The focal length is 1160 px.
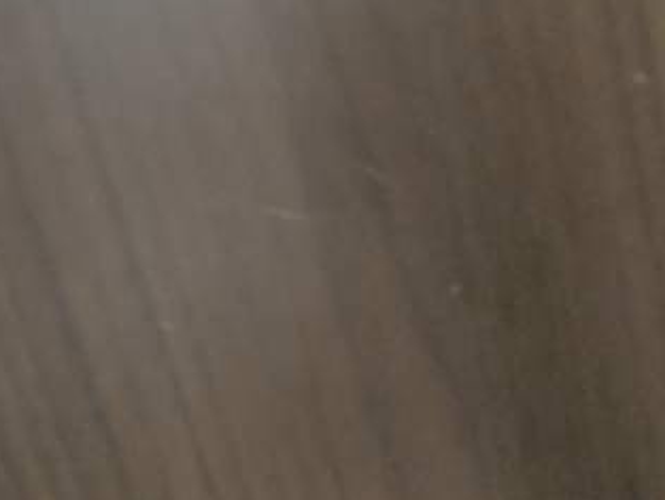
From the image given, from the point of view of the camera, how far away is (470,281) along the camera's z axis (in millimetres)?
189

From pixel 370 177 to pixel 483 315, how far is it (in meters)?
0.03

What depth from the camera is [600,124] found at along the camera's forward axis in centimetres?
17.9

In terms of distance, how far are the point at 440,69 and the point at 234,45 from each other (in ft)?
0.10

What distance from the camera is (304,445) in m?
0.20

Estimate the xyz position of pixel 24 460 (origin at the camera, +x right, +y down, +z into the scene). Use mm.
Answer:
(-52, 36, 206)

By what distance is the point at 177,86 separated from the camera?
0.18 metres

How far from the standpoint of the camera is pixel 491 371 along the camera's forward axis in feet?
0.64

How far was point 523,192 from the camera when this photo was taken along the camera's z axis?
18.4 centimetres

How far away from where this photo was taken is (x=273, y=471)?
203mm

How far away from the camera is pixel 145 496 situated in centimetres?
20.6

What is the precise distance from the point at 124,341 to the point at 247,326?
2.1 cm

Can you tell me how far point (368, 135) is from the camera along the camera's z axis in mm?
183

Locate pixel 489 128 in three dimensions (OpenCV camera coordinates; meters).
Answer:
(0.025, -0.019, 0.181)

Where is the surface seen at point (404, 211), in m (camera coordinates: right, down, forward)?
(0.012, -0.006, 0.186)
